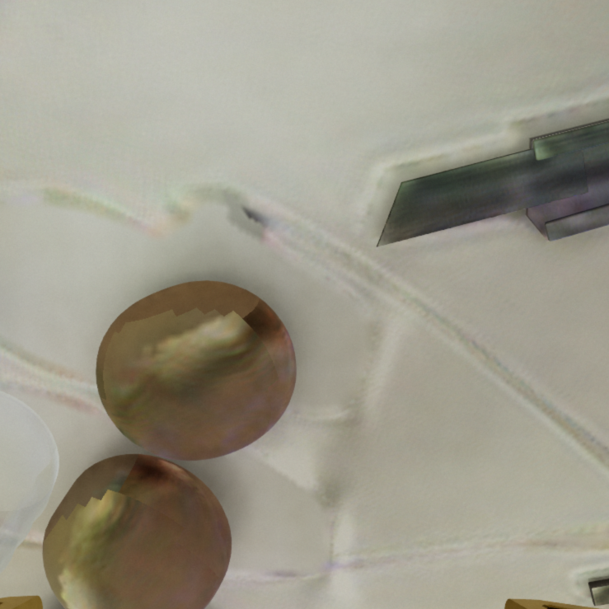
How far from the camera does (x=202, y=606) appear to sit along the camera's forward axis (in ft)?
0.725

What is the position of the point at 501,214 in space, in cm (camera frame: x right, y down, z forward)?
(5.7, -2.6, 20.1)

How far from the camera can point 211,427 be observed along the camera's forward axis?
19.1cm

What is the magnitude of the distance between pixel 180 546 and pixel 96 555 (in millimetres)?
25

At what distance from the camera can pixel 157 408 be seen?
18.9 cm

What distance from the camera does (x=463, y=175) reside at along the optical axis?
0.198 metres

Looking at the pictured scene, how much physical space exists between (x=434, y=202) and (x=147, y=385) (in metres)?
0.097

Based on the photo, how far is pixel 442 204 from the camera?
0.201m

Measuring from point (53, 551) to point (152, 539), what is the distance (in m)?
0.034

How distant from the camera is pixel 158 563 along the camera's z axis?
207mm

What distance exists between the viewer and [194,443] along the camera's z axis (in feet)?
0.639

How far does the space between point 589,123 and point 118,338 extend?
0.145 metres

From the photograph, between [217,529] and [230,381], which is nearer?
[230,381]

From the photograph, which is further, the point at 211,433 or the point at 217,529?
the point at 217,529

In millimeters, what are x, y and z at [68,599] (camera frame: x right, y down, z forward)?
(-73, 91, 214)

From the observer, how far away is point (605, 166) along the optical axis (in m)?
0.194

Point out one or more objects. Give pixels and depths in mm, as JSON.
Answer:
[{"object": "utility knife", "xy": [593, 157], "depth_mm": 194}, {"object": "brown ovoid", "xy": [189, 397], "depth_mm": 187}]
